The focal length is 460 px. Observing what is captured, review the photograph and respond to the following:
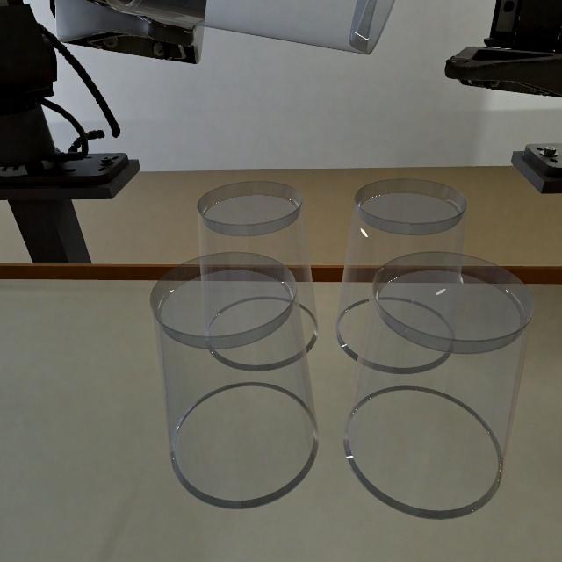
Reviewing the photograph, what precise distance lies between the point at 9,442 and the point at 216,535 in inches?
4.46

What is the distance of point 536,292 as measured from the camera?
0.29 meters

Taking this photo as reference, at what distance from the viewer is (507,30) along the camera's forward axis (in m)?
0.25

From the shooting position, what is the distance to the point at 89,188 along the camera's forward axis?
0.45 m

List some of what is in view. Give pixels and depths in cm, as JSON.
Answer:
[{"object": "drinking glass", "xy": [253, 416], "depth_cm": 16.0}]

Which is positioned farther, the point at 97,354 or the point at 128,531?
the point at 97,354

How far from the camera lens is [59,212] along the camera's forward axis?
20.04 inches

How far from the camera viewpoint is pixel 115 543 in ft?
0.57

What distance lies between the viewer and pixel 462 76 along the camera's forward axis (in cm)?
19.6

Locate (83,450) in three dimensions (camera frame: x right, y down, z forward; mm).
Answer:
(-91, 78, 210)

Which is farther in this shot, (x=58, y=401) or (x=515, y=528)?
(x=58, y=401)

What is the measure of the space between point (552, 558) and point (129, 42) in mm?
266

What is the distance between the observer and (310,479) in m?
0.19

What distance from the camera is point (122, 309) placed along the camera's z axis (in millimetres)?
299

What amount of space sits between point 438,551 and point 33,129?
48.6 cm

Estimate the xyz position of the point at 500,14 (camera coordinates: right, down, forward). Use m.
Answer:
(0.121, -0.147, 0.253)

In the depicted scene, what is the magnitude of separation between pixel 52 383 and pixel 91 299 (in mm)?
77

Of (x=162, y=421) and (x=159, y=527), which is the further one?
(x=162, y=421)
